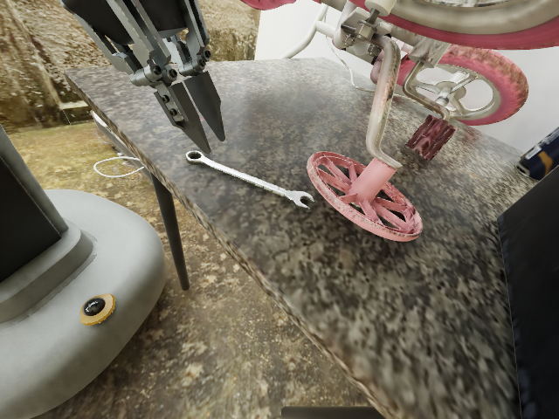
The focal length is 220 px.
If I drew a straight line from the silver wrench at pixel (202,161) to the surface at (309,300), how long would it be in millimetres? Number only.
171
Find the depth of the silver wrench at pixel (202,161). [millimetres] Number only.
228
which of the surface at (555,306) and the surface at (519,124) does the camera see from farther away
surface at (519,124)
